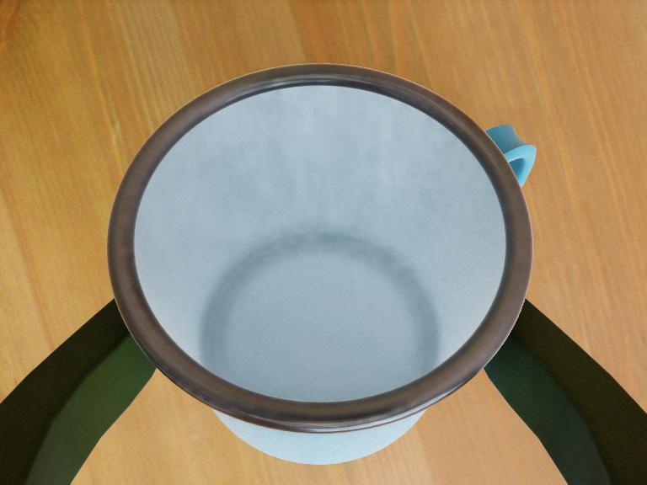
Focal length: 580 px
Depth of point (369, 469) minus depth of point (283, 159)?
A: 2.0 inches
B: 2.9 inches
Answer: B
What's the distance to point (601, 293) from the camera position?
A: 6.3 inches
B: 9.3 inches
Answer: B
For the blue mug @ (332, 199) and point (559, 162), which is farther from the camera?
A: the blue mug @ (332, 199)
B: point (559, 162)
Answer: B
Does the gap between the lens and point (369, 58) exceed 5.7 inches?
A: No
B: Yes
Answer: B
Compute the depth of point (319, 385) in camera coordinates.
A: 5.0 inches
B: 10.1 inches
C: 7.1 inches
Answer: C
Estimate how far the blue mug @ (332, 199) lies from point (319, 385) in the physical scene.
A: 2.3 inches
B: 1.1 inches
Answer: A
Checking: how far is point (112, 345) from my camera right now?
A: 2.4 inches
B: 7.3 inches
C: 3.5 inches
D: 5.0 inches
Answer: D
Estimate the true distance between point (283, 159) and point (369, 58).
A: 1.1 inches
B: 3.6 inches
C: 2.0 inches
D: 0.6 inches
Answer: B
